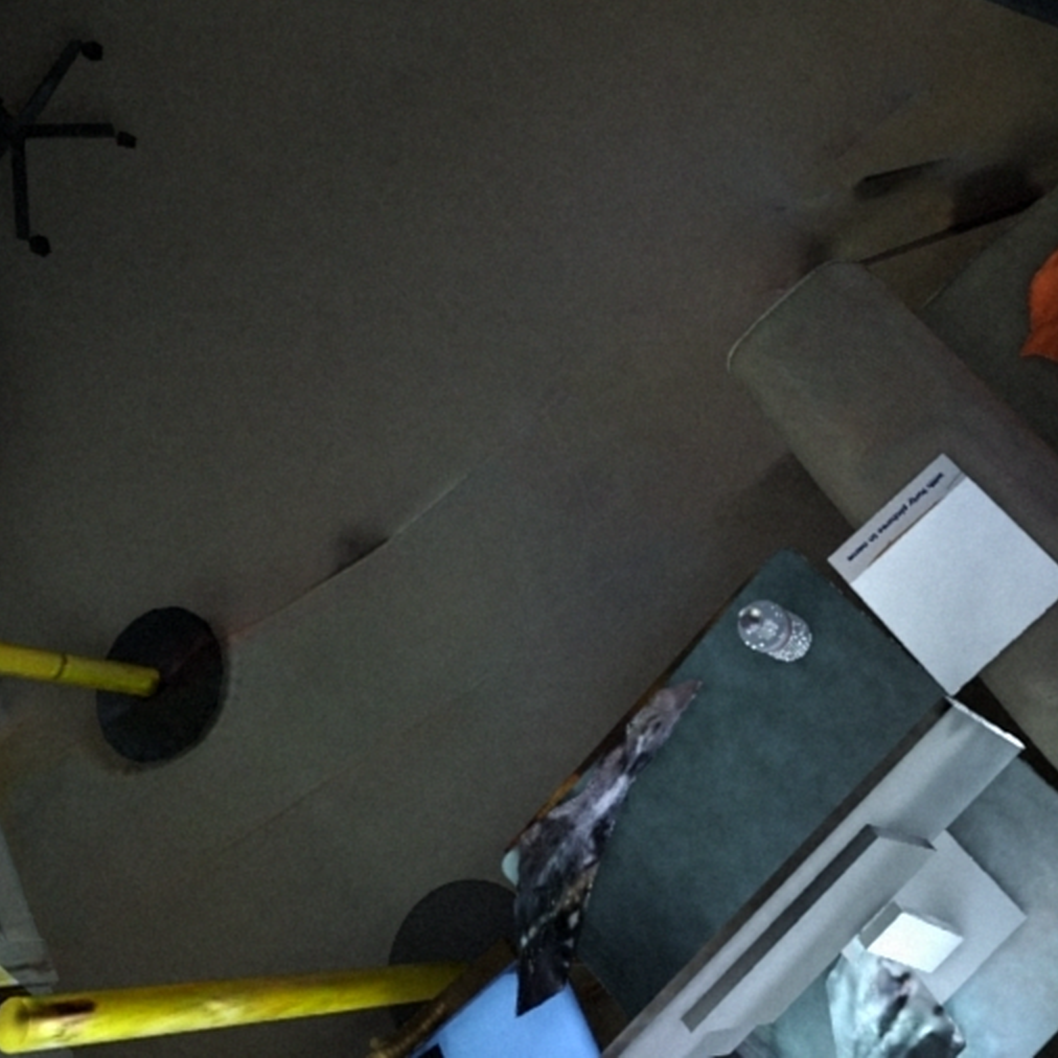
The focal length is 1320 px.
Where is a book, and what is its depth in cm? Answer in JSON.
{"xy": [973, 580], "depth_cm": 157.4}
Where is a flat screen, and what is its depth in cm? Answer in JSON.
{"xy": [780, 944], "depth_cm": 130.8}
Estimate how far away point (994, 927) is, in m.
1.575
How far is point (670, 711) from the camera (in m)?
1.795
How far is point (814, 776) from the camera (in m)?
1.718
